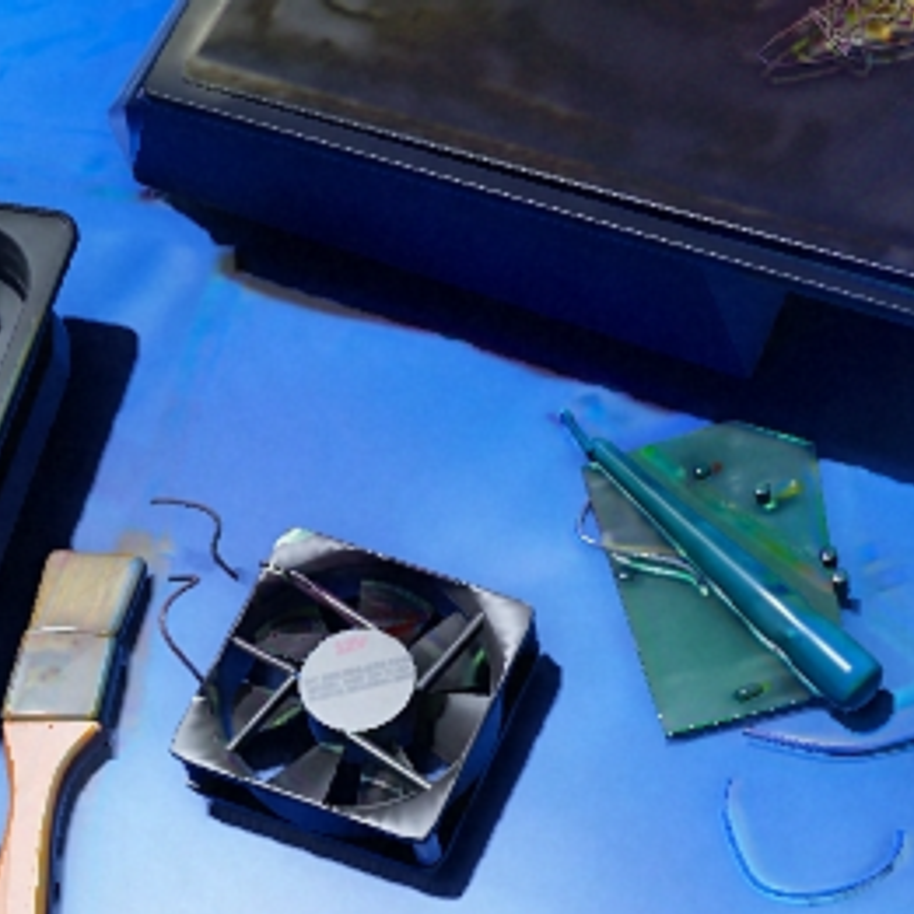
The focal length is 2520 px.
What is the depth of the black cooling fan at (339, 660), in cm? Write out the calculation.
Real size ≈ 8.3 cm
Edge pixels: (284, 826), (375, 553)
Apparent size = √((375 − 284)² + (826 − 553)²) = 288 px
Distance = focal length × real size ÷ apparent size = 2520 × 8.3 ÷ 288 = 72.6 cm
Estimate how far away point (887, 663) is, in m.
0.74
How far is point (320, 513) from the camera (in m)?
0.76
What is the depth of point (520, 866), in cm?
70.8
